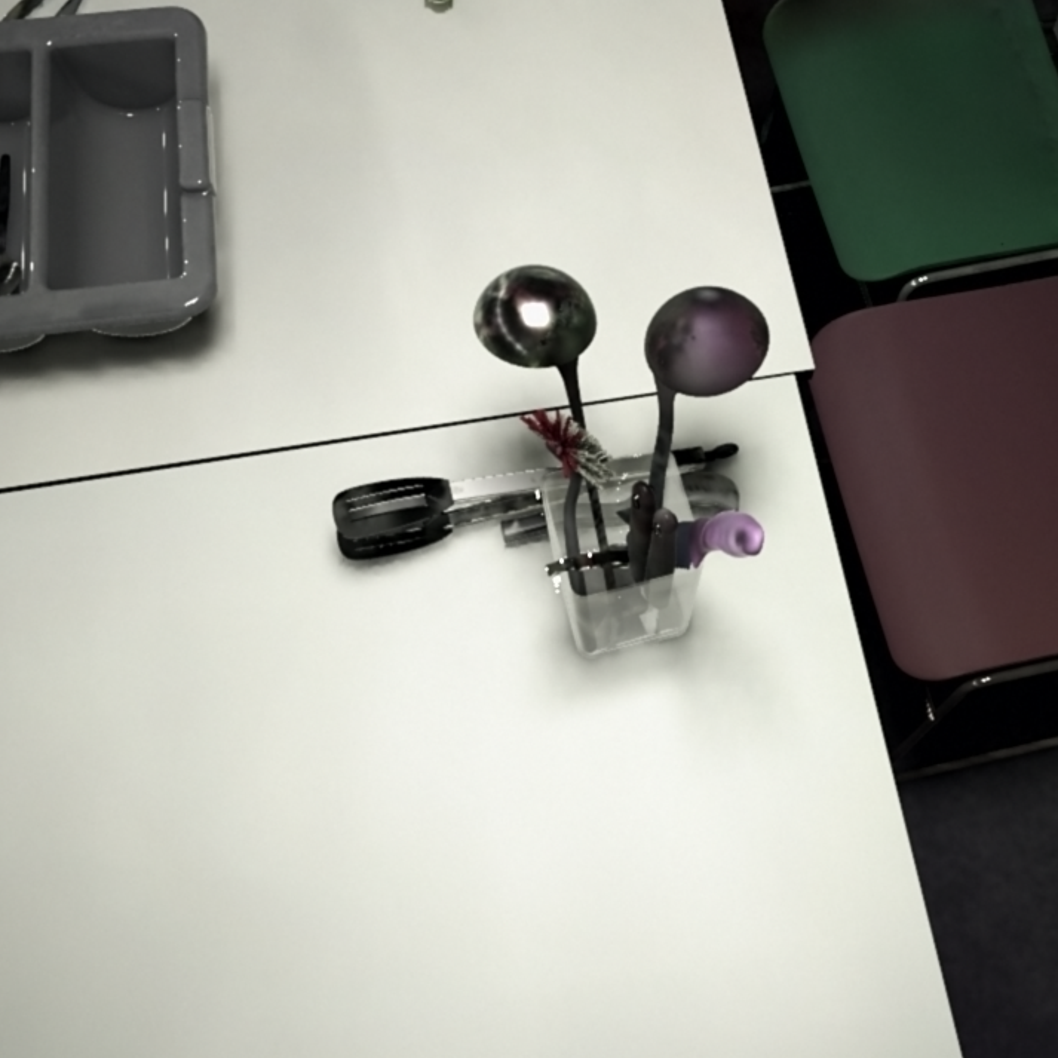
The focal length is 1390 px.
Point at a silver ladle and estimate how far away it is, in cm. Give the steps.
Position in the image: (534, 315)
Opposite edges: (528, 367), (589, 296)
Apparent size = √((589 - 528)² + (367 - 296)²) = 94 px
Physical size ≈ 7.0 cm
Distance from the camera = focal length · physical size / apparent size = 1390 · 7.0 / 94 = 103.5 cm
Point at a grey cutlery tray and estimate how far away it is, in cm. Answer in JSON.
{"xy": [82, 209], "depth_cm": 124.5}
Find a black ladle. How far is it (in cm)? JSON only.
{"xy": [695, 336], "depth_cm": 96.9}
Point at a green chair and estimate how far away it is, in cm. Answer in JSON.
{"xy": [901, 85], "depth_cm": 175.3}
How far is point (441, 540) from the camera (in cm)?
118.1
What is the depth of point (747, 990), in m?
1.056
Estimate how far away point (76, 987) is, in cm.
103.3
